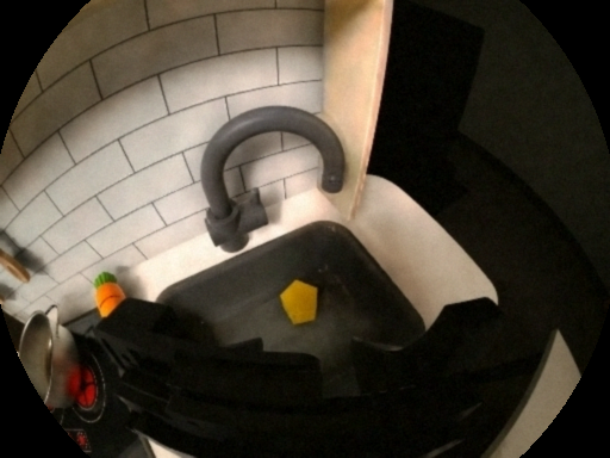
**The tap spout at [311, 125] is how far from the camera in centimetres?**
Approximately 14.2 centimeters

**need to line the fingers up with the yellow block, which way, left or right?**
Left

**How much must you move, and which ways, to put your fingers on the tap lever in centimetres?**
Left by 5.0 centimeters, up by 7.4 centimeters and forward by 10.1 centimeters

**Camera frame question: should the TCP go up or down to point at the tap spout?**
Up

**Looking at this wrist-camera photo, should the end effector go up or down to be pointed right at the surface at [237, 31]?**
Up

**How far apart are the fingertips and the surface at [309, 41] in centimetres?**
Approximately 25.1 centimeters

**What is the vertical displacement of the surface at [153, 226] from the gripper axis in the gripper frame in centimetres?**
Up by 6.4 centimeters

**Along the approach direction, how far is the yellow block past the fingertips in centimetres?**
Approximately 6.6 centimeters

